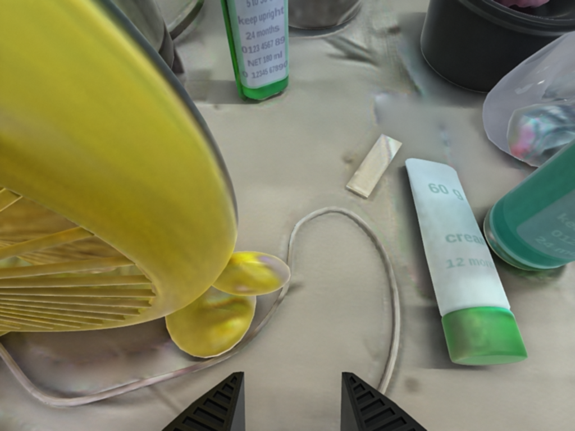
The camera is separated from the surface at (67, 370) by 0.175 m.
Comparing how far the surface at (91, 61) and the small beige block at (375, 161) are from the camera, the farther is the small beige block at (375, 161).
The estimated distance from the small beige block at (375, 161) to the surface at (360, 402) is 0.160 m.
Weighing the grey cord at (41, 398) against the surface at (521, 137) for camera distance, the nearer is the grey cord at (41, 398).
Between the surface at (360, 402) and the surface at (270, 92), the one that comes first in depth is the surface at (360, 402).
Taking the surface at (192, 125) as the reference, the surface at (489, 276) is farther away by 0.094 m.
